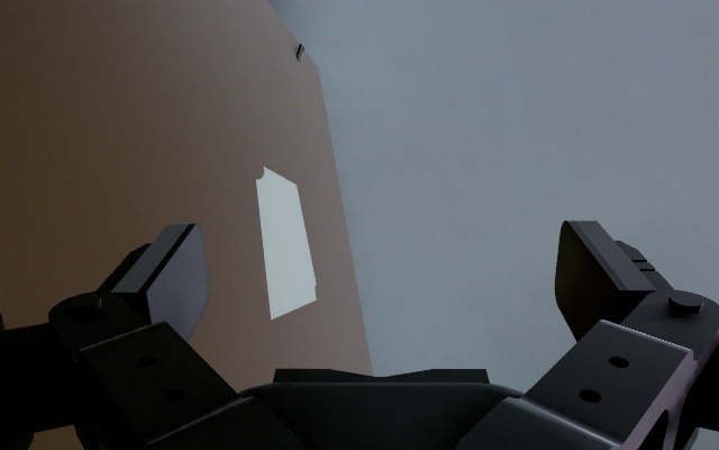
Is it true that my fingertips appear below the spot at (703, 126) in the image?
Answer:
Yes.
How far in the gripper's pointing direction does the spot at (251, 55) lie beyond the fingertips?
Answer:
It's 0.333 m.
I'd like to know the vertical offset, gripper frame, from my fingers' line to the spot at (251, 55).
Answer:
Moving 0.006 m up aligns it.
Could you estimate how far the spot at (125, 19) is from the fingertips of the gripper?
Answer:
I estimate 0.183 m.
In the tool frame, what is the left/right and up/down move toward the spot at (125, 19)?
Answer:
Move 0.112 m to the left and 0.045 m up.
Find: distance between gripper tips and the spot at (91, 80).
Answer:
Looks like 0.144 m.
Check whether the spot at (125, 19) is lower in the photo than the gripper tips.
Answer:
No.
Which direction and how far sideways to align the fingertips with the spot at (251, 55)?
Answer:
Roughly 0.097 m to the left.
